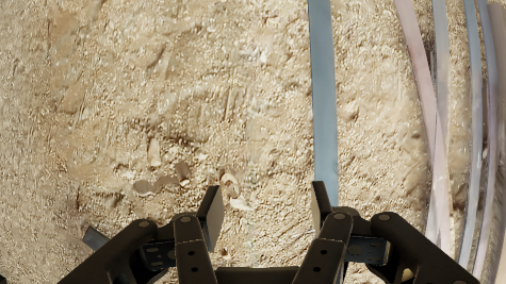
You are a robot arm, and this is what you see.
the grey rod seen at (473, 182) left or right of hand ... Right.
Aim at the spot at pixel (420, 70) image vertical direction ... Up.
fingertip aim correction toward the pinkish-grey rod seen at (419, 62) ... Right: 20.9cm and up: 7.7cm.
